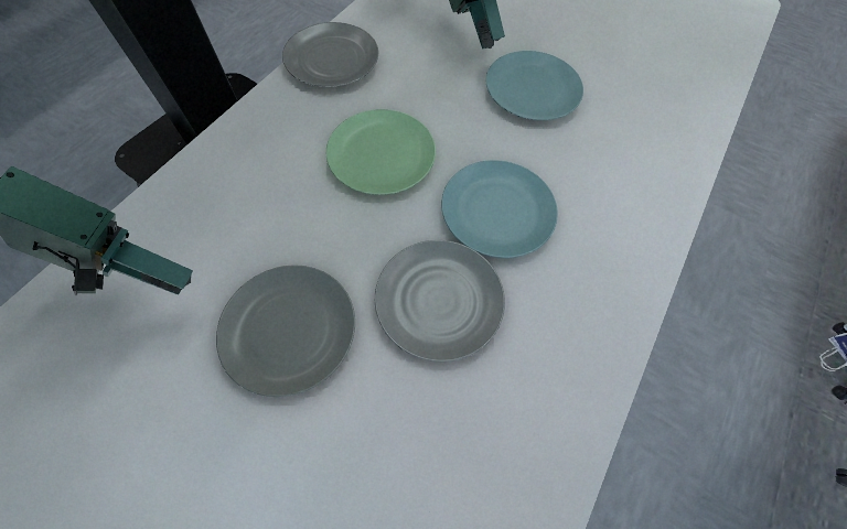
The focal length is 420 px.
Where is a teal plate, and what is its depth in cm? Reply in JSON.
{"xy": [531, 74], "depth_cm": 81.1}
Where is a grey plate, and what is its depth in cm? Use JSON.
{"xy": [261, 341], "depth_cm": 56.3}
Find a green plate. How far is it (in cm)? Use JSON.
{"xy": [365, 139], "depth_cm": 72.5}
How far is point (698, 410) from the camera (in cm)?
128.5
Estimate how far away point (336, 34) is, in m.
0.841
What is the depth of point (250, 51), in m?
1.934
